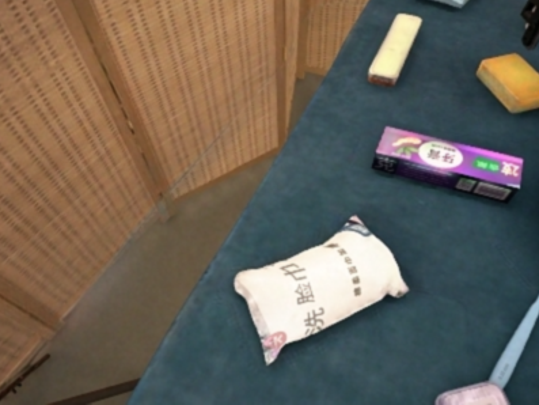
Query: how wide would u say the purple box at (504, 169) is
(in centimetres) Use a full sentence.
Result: The purple box at (504, 169) is roughly 6.5 cm across.
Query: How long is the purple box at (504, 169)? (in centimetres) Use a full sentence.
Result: In real life, the purple box at (504, 169) is about 18.8 cm long.
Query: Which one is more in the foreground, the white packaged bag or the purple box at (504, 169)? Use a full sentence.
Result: Depth-wise, of the white packaged bag and the purple box at (504, 169), the nearer is the white packaged bag.
